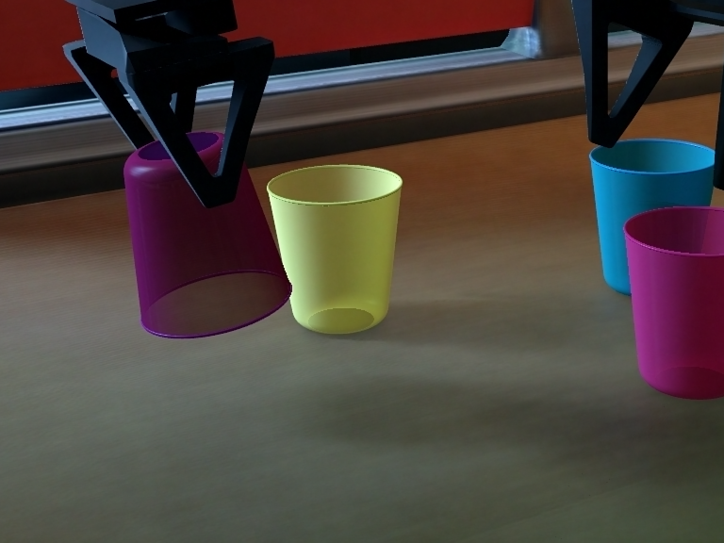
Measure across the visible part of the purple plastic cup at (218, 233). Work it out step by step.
Real size: about 6.6 cm
Endpoints: (132, 244), (269, 228)
Apparent size = sqrt((269 - 132)^2 + (244 - 228)^2) = 138 px
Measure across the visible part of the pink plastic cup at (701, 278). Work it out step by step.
Real size: about 10.5 cm
Endpoints: (701, 206), (701, 399)
Apparent size = 399 - 206 = 193 px
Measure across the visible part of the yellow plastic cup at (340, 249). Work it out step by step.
Real size: about 6.5 cm
Endpoints: (279, 249), (394, 249)
Apparent size = 394 - 279 = 115 px
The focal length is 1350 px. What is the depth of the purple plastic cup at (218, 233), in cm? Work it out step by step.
Depth = focal length * real size / apparent size = 1350 * 6.6 / 138 = 64.6 cm
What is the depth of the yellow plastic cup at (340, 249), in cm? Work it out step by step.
Depth = focal length * real size / apparent size = 1350 * 6.5 / 115 = 76.3 cm
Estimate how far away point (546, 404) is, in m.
0.685
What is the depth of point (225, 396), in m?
0.703
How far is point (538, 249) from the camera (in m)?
0.908
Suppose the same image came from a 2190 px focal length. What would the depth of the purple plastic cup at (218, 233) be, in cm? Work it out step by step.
Depth = focal length * real size / apparent size = 2190 * 6.6 / 138 = 104.7 cm
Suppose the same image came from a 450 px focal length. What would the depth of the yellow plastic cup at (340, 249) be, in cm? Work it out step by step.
Depth = focal length * real size / apparent size = 450 * 6.5 / 115 = 25.4 cm
